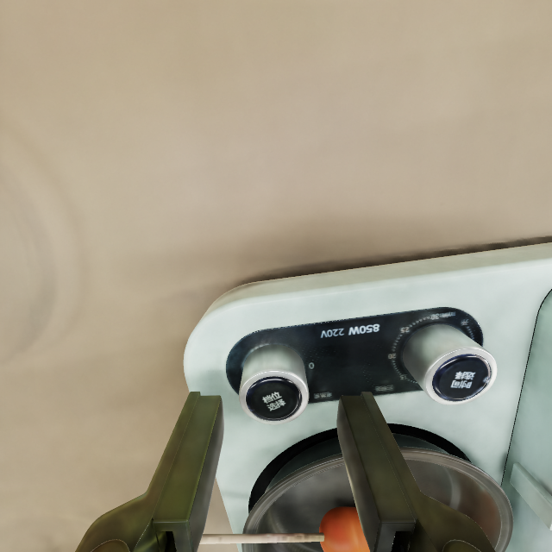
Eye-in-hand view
### How far left/right, up/down and in/out from the fingertips is point [92, 461], in m?
left 0.173m; down 0.137m; forward 0.066m

### Would point [61, 490] remain out ahead of the end effector after it moves 0.05m forward? (yes/no)
yes

### Estimate the distance between the fingertips and point [52, 84]. Give it in m.
~0.212m

